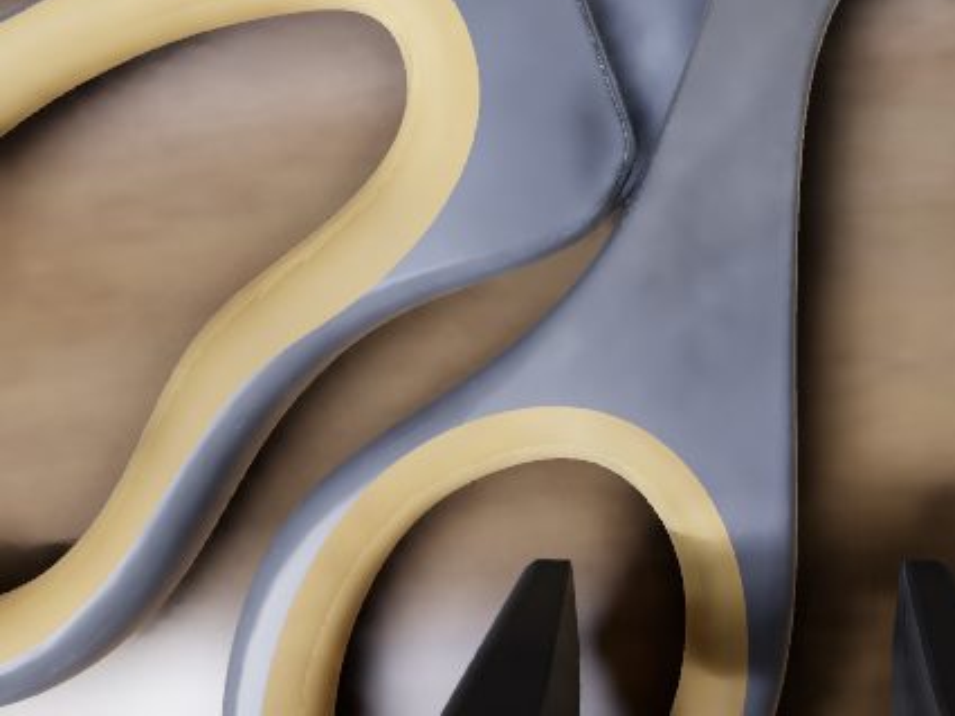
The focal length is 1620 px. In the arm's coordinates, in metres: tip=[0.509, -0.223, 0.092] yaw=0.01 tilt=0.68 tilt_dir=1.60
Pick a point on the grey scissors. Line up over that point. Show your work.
Grey scissors: pixel (553, 108)
Where the gripper would land: (737, 589)
Gap right in the picture ≈ -0.015 m
Gap up in the picture ≈ 0.038 m
Picture right, in the arm's axes = (cos(yaw), sin(yaw)) = (cos(0.01), sin(0.01)) = (1.000, 0.010)
Picture up, in the arm's axes = (-sin(yaw), cos(yaw)) = (-0.010, 1.000)
Move = gap right * picture right + gap up * picture up = -0.015 * (1.000, 0.010) + 0.038 * (-0.010, 1.000) = (-0.015, 0.038) m
New position = tip + move = (0.509, -0.223) + (-0.015, 0.038) = (0.494, -0.185) m
Length of the move = sqrt((-0.015)^2 + 0.038^2) = 0.041 m
Already lined up (within 0.02 m)? 0.041 >= 0.02, so no
